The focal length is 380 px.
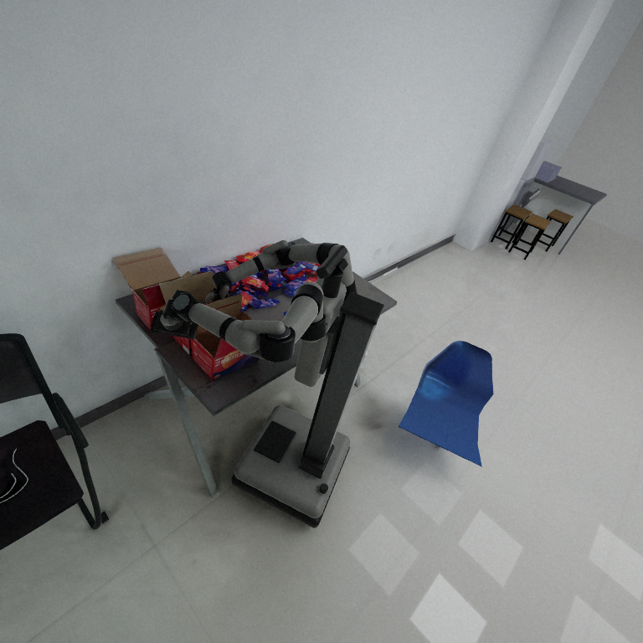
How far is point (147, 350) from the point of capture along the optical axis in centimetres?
208.5

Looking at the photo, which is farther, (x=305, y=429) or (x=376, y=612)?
(x=305, y=429)

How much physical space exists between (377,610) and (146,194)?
2062 millimetres

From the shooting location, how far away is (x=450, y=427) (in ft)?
7.122

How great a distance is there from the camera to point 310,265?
2178 mm

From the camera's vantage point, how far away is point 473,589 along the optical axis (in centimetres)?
179.4

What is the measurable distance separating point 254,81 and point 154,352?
1.473 meters

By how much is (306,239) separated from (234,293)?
808 mm

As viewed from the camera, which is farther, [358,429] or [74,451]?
[358,429]

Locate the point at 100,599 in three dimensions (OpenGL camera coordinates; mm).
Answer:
(-898, -1126, -1526)

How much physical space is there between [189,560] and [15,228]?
151.5 cm

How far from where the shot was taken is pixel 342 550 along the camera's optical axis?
1.820 metres

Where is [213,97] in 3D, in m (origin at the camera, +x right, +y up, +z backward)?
(-0.442, 0.921, -1.547)

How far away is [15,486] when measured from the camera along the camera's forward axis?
1.392 meters

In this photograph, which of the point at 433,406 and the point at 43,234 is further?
the point at 433,406

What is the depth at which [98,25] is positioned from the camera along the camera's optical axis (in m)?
1.165

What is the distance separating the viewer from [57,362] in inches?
68.07
